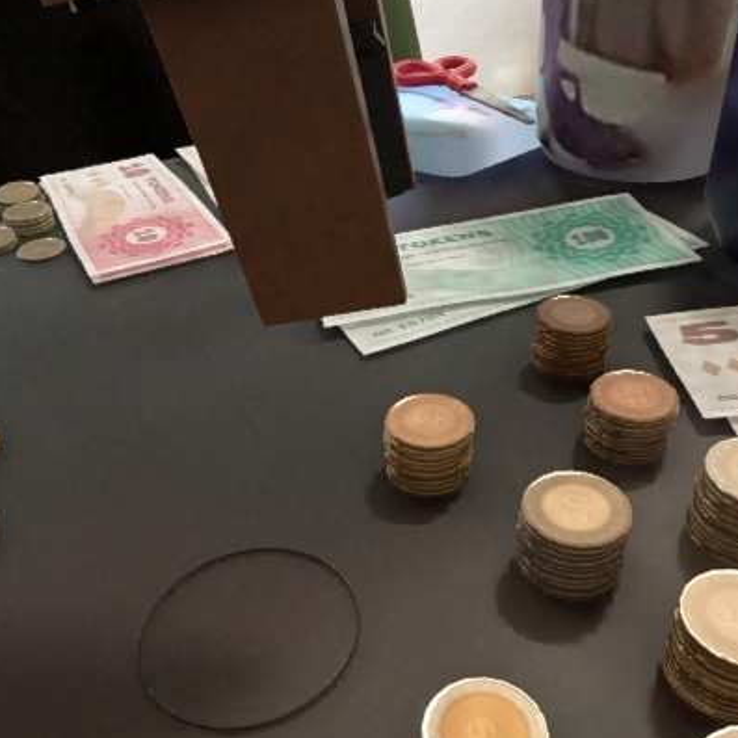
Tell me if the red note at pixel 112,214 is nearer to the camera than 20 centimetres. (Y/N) N
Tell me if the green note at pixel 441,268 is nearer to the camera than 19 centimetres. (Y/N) N
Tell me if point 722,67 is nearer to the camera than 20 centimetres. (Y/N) N
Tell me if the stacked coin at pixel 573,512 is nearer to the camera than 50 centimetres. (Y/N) Y
